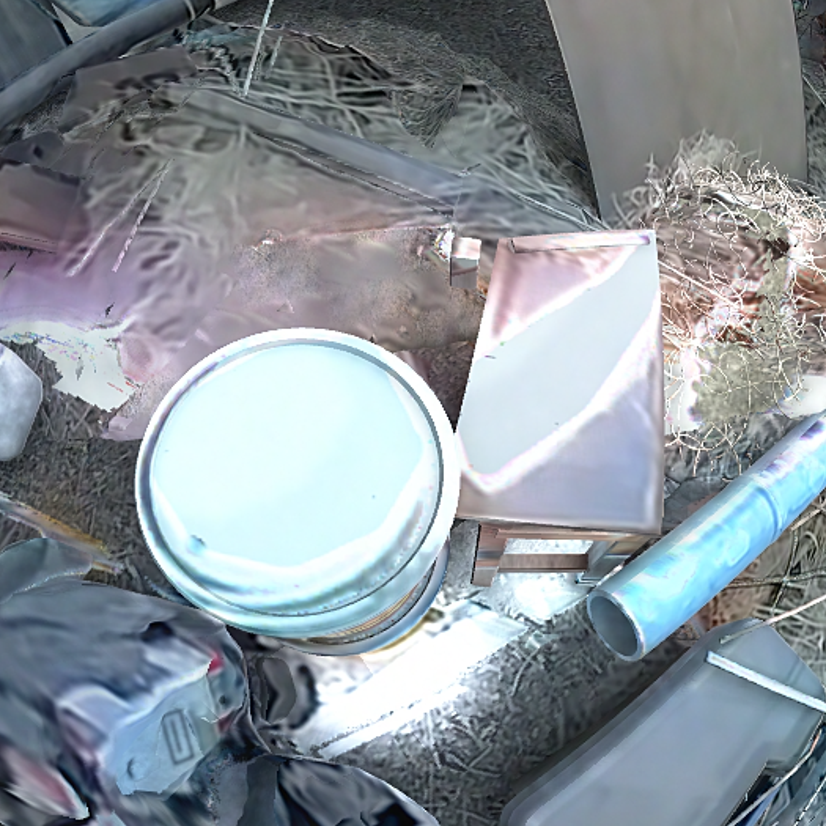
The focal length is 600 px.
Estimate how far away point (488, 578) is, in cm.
58.6
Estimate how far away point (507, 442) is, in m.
0.420
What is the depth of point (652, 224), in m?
0.675
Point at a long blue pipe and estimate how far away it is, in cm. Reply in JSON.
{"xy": [798, 468], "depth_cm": 47.0}
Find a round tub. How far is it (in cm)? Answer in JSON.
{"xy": [304, 477], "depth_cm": 35.1}
